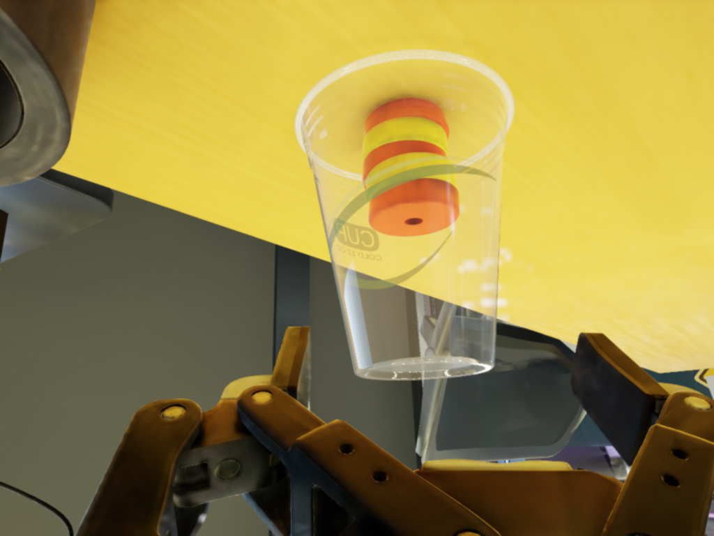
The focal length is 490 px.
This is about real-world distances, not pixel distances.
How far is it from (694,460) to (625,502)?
0.021 metres

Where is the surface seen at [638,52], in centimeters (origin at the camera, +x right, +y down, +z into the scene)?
(10.5, -8.0, 18.3)

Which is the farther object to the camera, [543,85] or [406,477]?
[543,85]

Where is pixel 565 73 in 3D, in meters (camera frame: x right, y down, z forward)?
(0.082, -0.076, 0.192)

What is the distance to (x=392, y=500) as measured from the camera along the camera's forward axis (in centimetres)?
7.8

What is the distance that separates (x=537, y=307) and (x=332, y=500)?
501 millimetres

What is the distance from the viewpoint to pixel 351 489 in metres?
0.080

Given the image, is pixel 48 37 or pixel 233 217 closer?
pixel 48 37

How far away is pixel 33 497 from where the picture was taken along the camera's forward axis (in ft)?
2.090

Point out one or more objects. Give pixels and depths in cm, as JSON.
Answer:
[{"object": "clear cup", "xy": [385, 232], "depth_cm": 17.1}]

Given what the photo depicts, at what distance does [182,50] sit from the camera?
17.4 centimetres

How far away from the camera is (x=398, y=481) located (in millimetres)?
82

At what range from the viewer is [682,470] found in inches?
3.38

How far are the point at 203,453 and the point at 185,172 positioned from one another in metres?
0.181

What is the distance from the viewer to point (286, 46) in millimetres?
174

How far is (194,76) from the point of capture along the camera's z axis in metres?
0.187

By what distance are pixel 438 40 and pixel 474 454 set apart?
986 millimetres

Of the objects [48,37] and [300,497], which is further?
[48,37]
